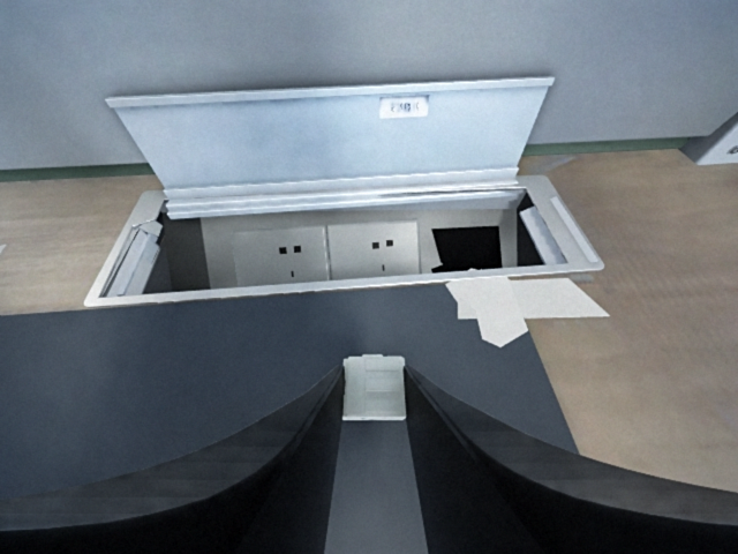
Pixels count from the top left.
Estimate how far from the lens the white terminal block at (x=371, y=375) is. Tell me briefly. Measured from the camera, the white terminal block at (x=371, y=375) is 11.0 centimetres away.
The outlet box lid at (x=418, y=118) is how far from the camera? Tell me briefly. The outlet box lid at (x=418, y=118) has a depth from the camera of 21.0 centimetres.
Depth to point (x=434, y=106), please. Tell me briefly. From the viewpoint of this photo, point (x=434, y=106) is 20.5 centimetres away.
Which one is closer to the lens, point (x=61, y=155) or point (x=348, y=25), in this image? Tell me briefly. In the depth comparison of point (x=61, y=155) and point (x=348, y=25), the closer one is point (x=348, y=25).
Given 40 centimetres, is point (x=295, y=76) nearer the camera than that? Write 1 for yes and 0 for no. 1
